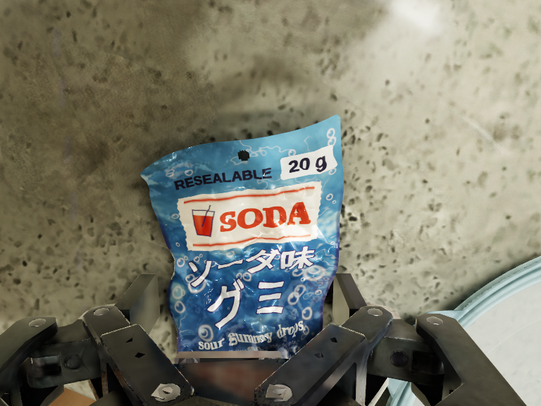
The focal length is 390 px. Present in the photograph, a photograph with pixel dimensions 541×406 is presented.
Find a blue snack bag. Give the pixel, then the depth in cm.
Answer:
(243, 267), 16.6 cm

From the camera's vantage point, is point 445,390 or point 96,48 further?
point 96,48

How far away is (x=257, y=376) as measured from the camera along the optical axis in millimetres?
106

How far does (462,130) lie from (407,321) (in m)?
0.091

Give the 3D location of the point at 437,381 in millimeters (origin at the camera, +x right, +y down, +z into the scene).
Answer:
(54, 58, 126)

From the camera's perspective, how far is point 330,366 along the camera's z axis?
9.7 centimetres

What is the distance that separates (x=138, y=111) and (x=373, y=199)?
0.110 meters

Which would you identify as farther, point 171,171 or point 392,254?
point 392,254

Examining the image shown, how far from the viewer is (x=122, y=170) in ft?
0.555

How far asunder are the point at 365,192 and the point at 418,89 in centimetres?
4.9

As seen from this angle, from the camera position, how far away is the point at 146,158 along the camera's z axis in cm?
16.8

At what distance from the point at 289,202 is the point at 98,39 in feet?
0.342

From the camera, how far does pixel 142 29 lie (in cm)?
15.9

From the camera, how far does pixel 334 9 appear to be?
15.8cm

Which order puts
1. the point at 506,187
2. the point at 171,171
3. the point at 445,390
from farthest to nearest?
the point at 506,187, the point at 171,171, the point at 445,390

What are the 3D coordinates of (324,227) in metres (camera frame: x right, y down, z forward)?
(0.024, 0.011, 0.170)

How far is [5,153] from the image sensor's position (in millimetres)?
167

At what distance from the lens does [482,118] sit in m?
0.167
